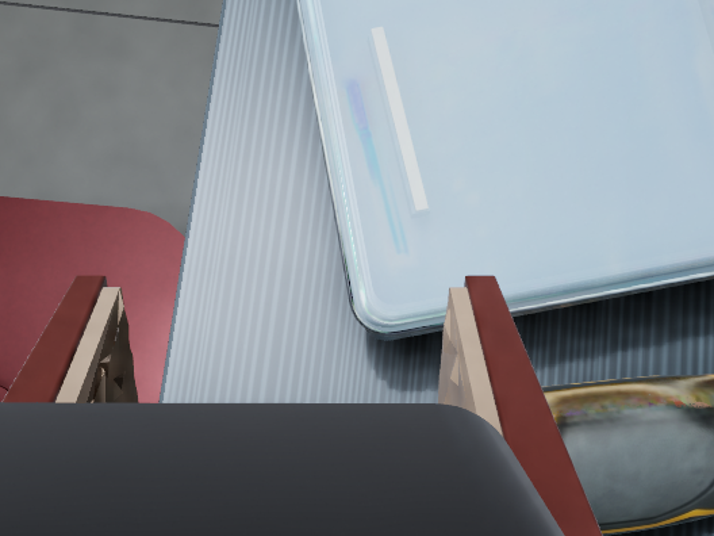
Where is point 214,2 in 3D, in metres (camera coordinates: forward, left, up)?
(1.077, 0.173, 0.322)

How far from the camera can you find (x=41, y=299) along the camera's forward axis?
2.486 feet

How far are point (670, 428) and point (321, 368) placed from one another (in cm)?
8.9

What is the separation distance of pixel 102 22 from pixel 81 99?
101mm

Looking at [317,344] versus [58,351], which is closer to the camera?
[58,351]

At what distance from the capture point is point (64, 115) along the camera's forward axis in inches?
40.96

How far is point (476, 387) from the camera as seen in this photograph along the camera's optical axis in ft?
0.288

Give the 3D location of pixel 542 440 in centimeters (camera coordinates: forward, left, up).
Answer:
(8.0, -1.7, -1.5)

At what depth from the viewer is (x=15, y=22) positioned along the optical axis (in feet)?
3.497

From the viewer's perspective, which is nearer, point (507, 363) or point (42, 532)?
point (42, 532)

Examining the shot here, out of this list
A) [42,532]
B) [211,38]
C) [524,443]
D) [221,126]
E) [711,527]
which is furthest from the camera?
[211,38]

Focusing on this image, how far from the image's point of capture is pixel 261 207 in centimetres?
25.1

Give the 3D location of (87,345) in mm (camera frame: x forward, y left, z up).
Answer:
(93, 28, -8)

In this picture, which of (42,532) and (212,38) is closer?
(42,532)

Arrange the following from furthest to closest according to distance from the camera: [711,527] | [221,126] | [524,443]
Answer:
[221,126] > [711,527] > [524,443]

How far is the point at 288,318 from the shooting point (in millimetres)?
245

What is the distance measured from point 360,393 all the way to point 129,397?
5.47 inches

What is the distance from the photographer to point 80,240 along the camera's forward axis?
77.0 centimetres

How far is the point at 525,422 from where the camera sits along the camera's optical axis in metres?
0.082

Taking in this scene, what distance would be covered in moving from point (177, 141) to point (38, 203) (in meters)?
0.284

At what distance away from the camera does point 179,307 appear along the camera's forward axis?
0.245 metres

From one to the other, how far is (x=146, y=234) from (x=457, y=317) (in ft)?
2.304
